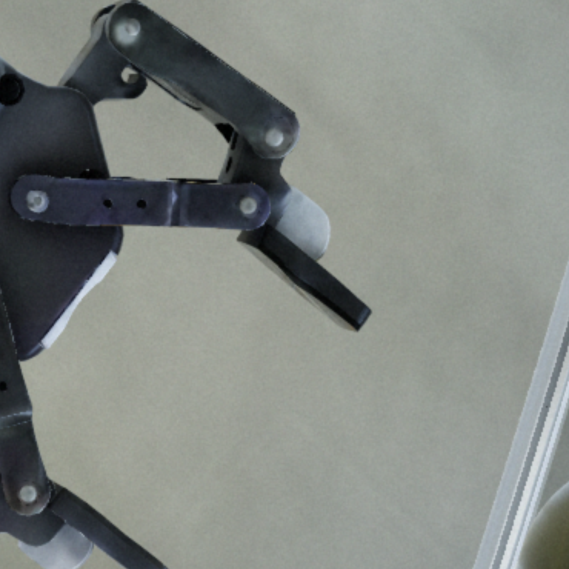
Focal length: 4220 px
the surface at (145, 83) depth estimate: 109.5 cm
the surface at (209, 25) depth estimate: 203.8 cm
the surface at (448, 134) depth estimate: 203.1 cm
